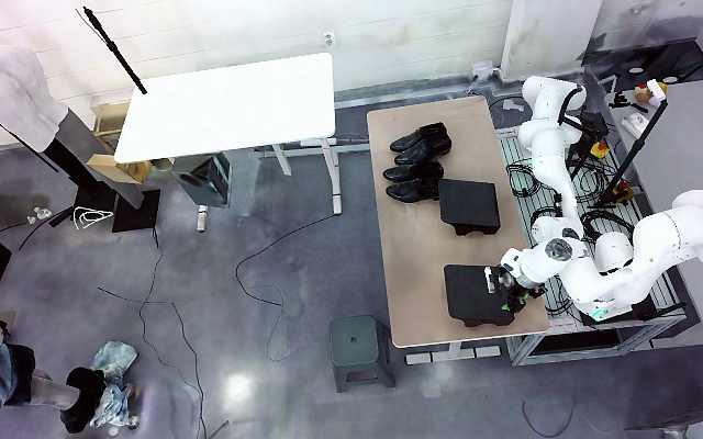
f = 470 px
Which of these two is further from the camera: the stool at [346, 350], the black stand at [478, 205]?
stool
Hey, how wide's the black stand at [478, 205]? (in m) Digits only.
0.25
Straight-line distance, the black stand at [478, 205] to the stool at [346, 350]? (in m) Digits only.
0.94
